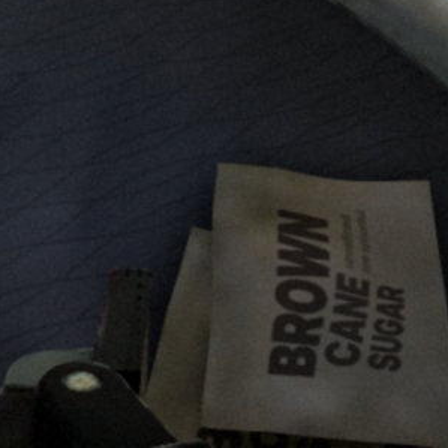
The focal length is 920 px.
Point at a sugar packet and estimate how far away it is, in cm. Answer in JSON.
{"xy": [379, 358], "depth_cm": 18.3}
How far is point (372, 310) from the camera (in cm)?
18.8
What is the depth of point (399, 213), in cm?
20.3
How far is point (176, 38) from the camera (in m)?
0.24
